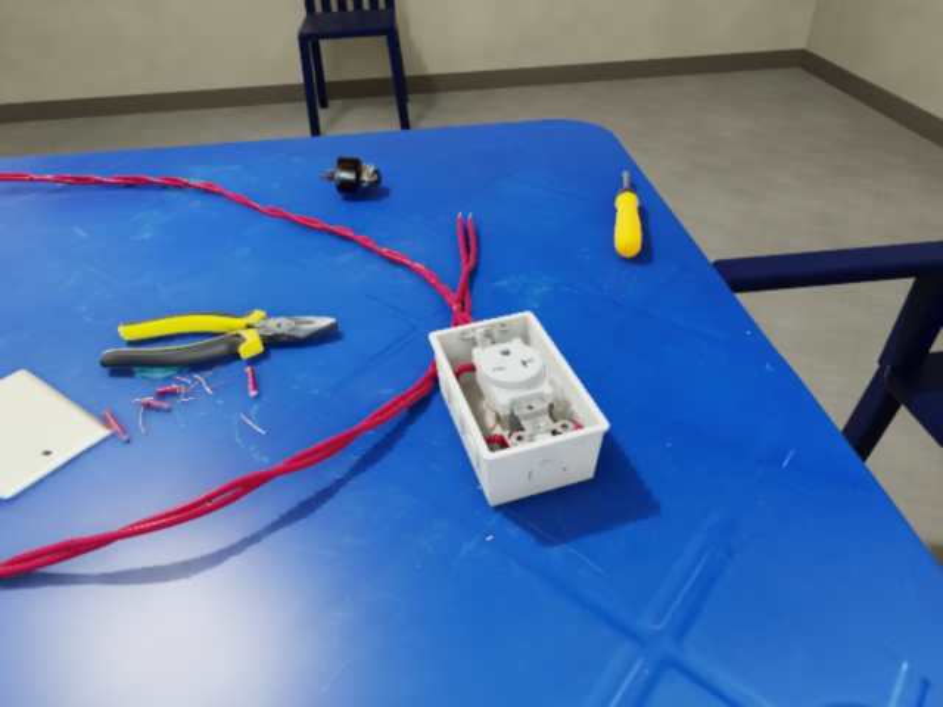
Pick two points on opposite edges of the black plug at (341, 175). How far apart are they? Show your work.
True size ≈ 5.9 cm
Edges: (321, 175), (379, 175)
Size in the image = 379 - 321 = 58 px
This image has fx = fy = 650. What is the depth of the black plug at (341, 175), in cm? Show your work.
Depth = focal length · true size / size in the image = 650 · 5.9 / 58 = 66.1 cm
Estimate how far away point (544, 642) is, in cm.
29.4
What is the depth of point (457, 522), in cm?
34.8
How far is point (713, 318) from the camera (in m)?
0.480
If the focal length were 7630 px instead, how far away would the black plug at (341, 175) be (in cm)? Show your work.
Depth = focal length · true size / size in the image = 7630 · 5.9 / 58 = 776.2 cm
